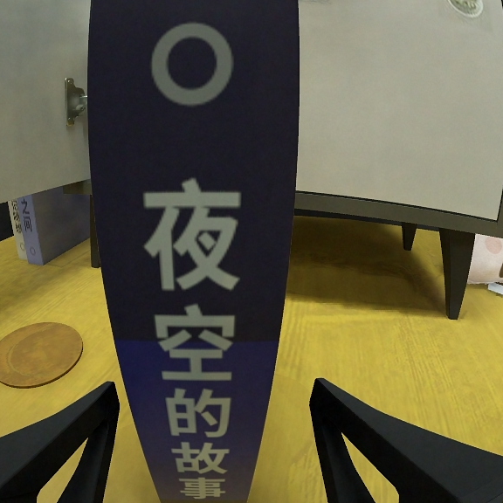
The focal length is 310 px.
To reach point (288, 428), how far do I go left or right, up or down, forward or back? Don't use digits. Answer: right: fifty-three millimetres / down: ninety-four millimetres / forward: fifty-nine millimetres
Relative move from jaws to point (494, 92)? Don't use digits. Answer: right: two hundred seventy-eight millimetres / up: one hundred seventy-seven millimetres / forward: one hundred thirty-seven millimetres
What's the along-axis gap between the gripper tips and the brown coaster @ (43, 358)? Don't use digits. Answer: one hundred nineteen millimetres
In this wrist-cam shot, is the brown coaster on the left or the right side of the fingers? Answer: left
